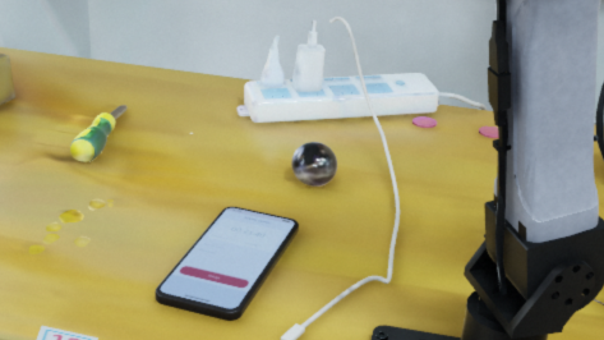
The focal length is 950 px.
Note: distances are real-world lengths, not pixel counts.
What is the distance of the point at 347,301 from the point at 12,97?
1.826 feet

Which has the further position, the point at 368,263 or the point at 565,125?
the point at 368,263

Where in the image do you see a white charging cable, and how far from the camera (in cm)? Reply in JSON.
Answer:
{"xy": [290, 334], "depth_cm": 76.1}

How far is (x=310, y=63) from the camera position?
1.140 m

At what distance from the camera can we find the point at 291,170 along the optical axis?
1031 mm

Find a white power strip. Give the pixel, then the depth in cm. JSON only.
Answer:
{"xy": [308, 108], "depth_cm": 114.0}

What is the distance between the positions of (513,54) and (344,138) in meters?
0.527

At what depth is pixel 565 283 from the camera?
0.648 metres

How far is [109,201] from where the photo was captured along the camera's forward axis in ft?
3.119

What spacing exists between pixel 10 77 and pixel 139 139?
19.6 cm

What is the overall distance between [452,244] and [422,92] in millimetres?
309

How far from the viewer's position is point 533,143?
2.003ft

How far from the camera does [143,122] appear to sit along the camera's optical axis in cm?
112.4

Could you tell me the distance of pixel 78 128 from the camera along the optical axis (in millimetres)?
1099

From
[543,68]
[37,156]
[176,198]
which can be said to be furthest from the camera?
[37,156]

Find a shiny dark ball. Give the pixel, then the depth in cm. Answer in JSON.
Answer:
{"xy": [318, 166], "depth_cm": 98.0}

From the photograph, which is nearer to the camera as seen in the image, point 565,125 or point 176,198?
point 565,125

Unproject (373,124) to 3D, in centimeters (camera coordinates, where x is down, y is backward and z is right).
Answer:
(-5.5, -115.1, 8.7)

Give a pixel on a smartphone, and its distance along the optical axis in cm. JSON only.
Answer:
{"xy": [199, 283], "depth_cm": 81.1}

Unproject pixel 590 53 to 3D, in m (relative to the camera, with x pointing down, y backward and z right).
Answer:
(-0.072, -0.590, 0.178)

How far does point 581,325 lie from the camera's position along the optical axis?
804 mm
